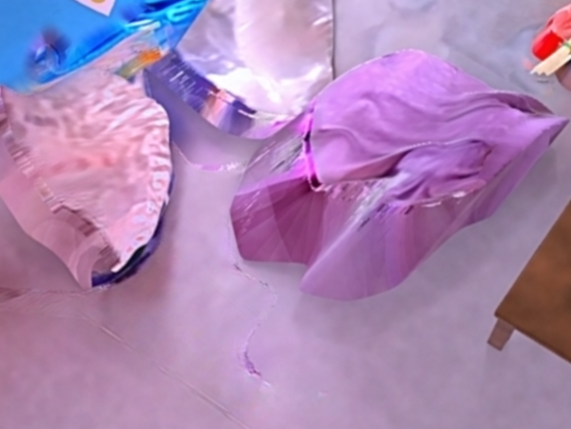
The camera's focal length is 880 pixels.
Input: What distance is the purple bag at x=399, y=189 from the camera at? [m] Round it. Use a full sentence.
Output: Relative to the camera, the purple bag at x=399, y=189 sits at a depth of 1.8 meters.
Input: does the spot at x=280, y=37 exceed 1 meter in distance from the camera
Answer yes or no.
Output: yes
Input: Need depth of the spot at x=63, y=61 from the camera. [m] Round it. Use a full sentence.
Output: The camera depth at the spot at x=63, y=61 is 2.0 meters.
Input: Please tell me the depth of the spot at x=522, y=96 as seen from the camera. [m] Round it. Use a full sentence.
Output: The range from the camera to the spot at x=522, y=96 is 2.0 meters.
